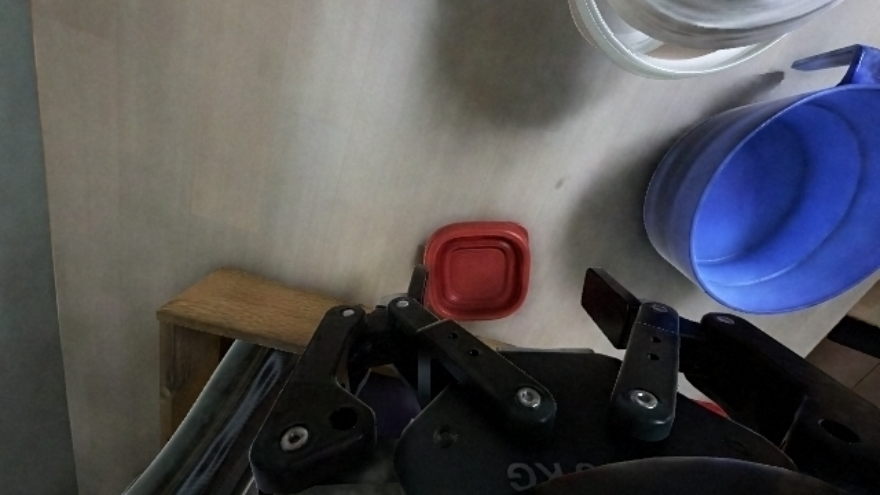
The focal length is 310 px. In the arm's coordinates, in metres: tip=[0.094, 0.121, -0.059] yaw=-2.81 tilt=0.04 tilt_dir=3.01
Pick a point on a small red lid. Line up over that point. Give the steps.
Small red lid: at (472, 286)
Where the gripper would land: (492, 253)
Error right in the picture ≈ -0.011 m
Error up in the picture ≈ -0.024 m
Picture right, in the arm's axes = (cos(yaw), sin(yaw)) = (cos(-2.81), sin(-2.81)) = (-0.946, -0.326)
Picture up, in the arm's axes = (-sin(yaw), cos(yaw)) = (0.326, -0.946)
Move = error right * picture right + error up * picture up = -0.011 * (-0.946, -0.326) + (-0.024) * (0.326, -0.946) = (0.003, 0.026) m
New position = tip + move = (0.094, 0.121) + (0.003, 0.026) = (0.097, 0.147) m
Distance to move = sqrt(0.003^2 + 0.026^2) = 0.026 m
Lined up already (within 0.02 m)? 0.026 >= 0.02, so no
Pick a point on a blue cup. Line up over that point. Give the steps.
Blue cup: at (751, 231)
Where the gripper would land: (492, 253)
Error right in the picture ≈ 0.161 m
Error up in the picture ≈ 0.017 m
Picture right, in the arm's axes = (cos(yaw), sin(yaw)) = (cos(-2.81), sin(-2.81)) = (-0.946, -0.326)
Picture up, in the arm's axes = (-sin(yaw), cos(yaw)) = (0.326, -0.946)
Move = error right * picture right + error up * picture up = 0.161 * (-0.946, -0.326) + 0.017 * (0.326, -0.946) = (-0.147, -0.069) m
New position = tip + move = (0.094, 0.121) + (-0.147, -0.069) = (-0.053, 0.052) m
Distance to move = sqrt((-0.147)^2 + (-0.069)^2) = 0.162 m
Lined up already (within 0.02 m)? 0.162 >= 0.02, so no
